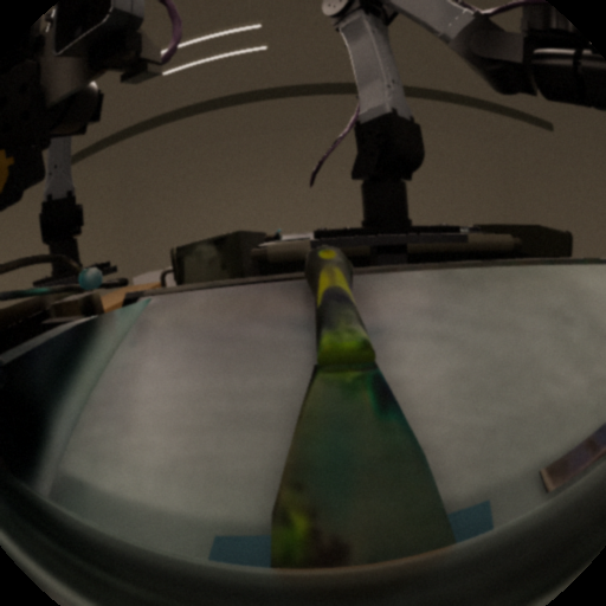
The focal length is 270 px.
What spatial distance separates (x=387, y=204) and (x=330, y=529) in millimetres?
321

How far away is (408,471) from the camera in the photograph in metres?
0.081

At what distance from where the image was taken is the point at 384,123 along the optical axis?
0.255 metres

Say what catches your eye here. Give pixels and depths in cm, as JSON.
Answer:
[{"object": "long flat blade", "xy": [553, 472], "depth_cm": 6.2}, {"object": "putty knife", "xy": [331, 491], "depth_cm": 7.9}]

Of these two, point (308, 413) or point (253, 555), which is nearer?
point (253, 555)

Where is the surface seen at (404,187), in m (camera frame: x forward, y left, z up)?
(0.301, -0.128, 0.146)

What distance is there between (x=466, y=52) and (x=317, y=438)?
33.5cm

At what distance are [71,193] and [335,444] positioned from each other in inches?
20.55

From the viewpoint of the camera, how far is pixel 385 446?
0.296 ft

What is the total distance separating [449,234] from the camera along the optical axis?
0.300 metres

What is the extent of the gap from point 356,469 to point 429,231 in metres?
0.302

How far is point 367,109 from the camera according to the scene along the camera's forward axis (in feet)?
0.884

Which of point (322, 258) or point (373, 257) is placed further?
point (373, 257)

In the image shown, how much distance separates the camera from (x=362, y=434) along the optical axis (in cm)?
9.6

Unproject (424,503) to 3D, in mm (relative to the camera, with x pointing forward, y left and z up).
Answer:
(70, -43, -72)

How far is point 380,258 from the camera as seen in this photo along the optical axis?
0.331 meters

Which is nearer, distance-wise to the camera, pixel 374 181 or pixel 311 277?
pixel 311 277

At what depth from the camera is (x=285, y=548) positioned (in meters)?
0.063
